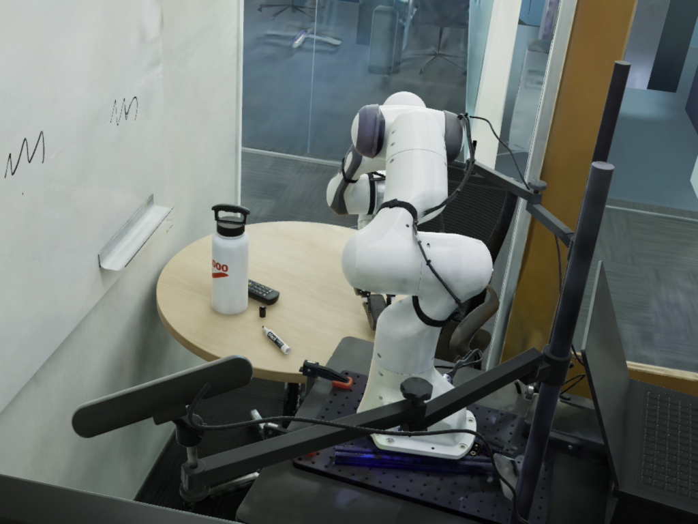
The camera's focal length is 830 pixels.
### If I'm looking through this camera, how far away is the laptop at pixel (651, 421)? (Unit: centimeters) Round it. Spell it out.
One hundred fifty centimetres.

### Out of pixel (475, 387) and the white water bottle at pixel (230, 286), which one is the farther away?
The white water bottle at pixel (230, 286).

### Need the farther of the black remote control at pixel (262, 294) and pixel (354, 444) from the camera.
The black remote control at pixel (262, 294).

### camera to pixel (442, 159) distance pls
(Unit: centimeters) Round it. Spell it out.
One hundred forty-six centimetres.

### Pixel (24, 492) closer than 50 centimetres to the lens?
Yes.

### Range to pixel (89, 3)? (Unit: centimeters) Round it. Spell it out.
One hundred sixty centimetres.

### Along the viewing direction, how far away is pixel (602, 497)? (Unit: centimeters) Round it. Spell it out.
One hundred fifty-two centimetres.

